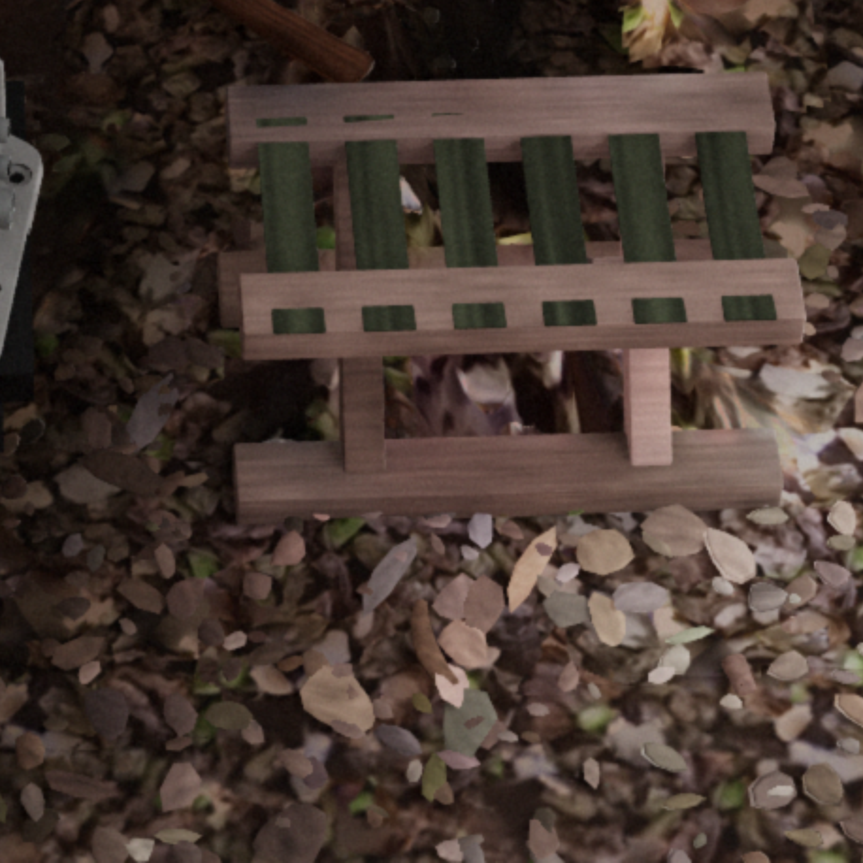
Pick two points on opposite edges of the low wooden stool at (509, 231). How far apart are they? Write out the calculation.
True size: about 23.9 cm
Endpoints: (505, 79), (517, 515)
Size in pixels = sqrt((517 - 505)^2 + (515 - 79)^2) = 436 px
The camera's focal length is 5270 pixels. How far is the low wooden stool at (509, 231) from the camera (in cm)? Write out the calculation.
Depth = focal length * true size / size in pixels = 5270 * 23.9 / 436 = 288.9 cm
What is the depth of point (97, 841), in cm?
274.8
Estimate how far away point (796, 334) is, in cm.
281.0
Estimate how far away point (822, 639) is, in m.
2.846
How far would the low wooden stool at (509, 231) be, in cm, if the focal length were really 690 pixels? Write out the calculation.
Depth = focal length * true size / size in pixels = 690 * 23.9 / 436 = 37.8 cm
